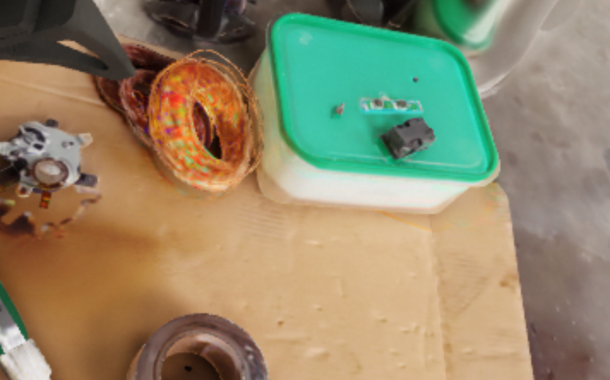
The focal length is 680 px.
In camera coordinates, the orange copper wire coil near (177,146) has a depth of 48.3 cm.
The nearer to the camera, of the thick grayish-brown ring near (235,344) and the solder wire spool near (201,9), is the thick grayish-brown ring.
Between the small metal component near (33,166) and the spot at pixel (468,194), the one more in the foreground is the small metal component near (33,166).
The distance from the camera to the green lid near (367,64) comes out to 56.1 cm.
